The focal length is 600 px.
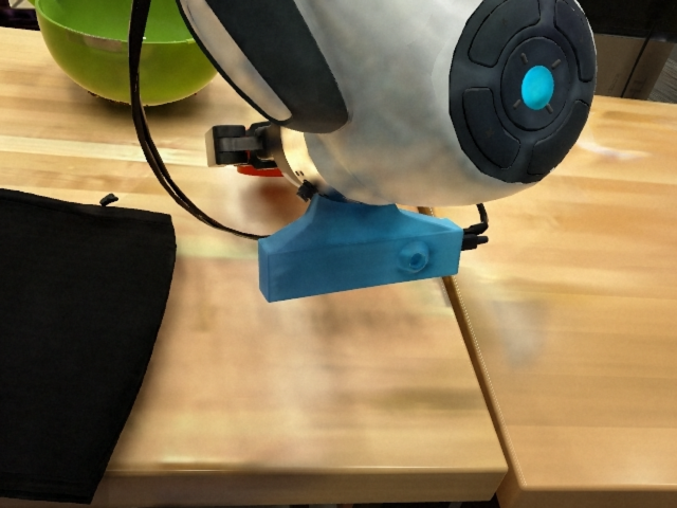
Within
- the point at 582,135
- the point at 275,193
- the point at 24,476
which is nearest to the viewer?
the point at 24,476

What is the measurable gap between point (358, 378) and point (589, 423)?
0.505ft

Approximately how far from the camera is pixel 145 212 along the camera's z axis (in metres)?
0.46

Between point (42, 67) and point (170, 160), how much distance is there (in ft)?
0.78

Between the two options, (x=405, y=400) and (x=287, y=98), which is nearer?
(x=287, y=98)

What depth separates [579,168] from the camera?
0.67m

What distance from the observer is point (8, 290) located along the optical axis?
38.0cm

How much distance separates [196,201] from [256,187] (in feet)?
0.19

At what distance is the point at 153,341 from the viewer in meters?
0.37

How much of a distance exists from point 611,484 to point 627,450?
0.03 metres

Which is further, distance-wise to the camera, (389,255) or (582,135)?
(582,135)

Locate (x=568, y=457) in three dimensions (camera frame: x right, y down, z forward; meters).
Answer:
(0.141, 0.125, 0.370)

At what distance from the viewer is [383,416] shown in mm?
375

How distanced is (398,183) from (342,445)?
6.99 inches

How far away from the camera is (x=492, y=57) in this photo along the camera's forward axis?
7.74 inches

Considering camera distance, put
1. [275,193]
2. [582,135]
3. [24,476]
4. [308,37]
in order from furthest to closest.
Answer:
1. [582,135]
2. [275,193]
3. [24,476]
4. [308,37]

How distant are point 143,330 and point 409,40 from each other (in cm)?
25.2

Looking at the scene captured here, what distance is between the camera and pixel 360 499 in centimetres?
36.3

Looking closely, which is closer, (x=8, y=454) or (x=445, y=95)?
(x=445, y=95)

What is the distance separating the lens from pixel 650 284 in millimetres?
523

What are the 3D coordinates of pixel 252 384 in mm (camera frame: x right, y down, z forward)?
(-54, 82, 379)

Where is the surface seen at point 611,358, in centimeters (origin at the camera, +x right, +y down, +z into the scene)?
(20.2, 7.7, 44.4)

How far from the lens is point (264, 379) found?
1.258 ft
